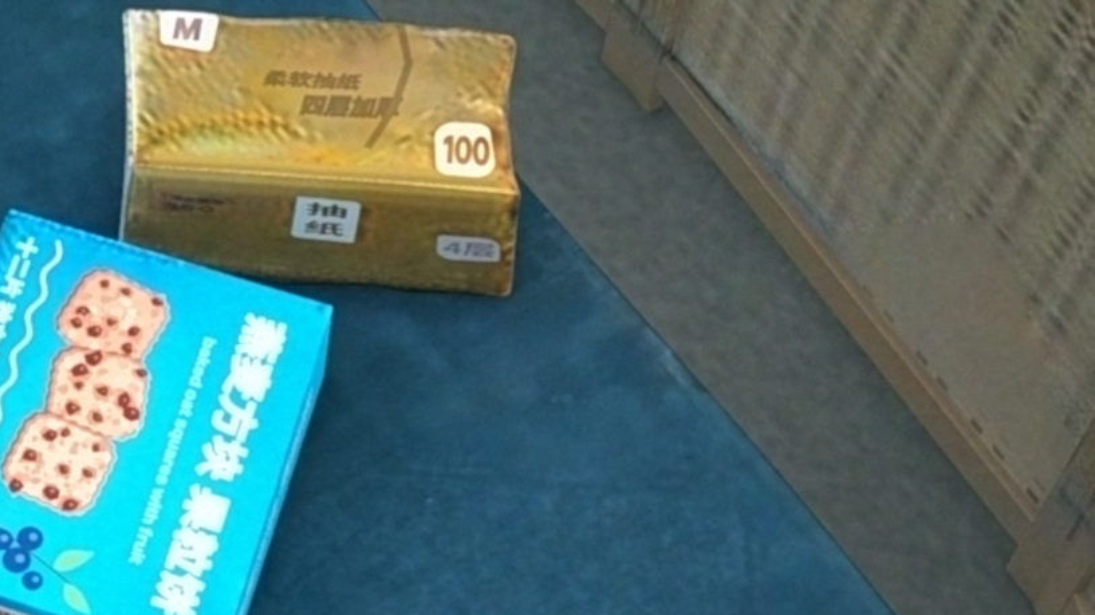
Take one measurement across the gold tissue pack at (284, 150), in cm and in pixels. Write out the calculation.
True size ≈ 15.0 cm
Edge pixels: (126, 141), (511, 163)
Size in pixels = √((511 - 126)² + (163 - 141)²) = 386 px
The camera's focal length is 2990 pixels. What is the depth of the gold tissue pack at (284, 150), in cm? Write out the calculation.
Depth = focal length × true size / size in pixels = 2990 × 15.0 / 386 = 116.2 cm
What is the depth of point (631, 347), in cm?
120.6
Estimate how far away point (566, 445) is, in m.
1.184
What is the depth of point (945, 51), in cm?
180.7
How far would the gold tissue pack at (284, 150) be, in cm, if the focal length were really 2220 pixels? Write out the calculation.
Depth = focal length × true size / size in pixels = 2220 × 15.0 / 386 = 86.3 cm
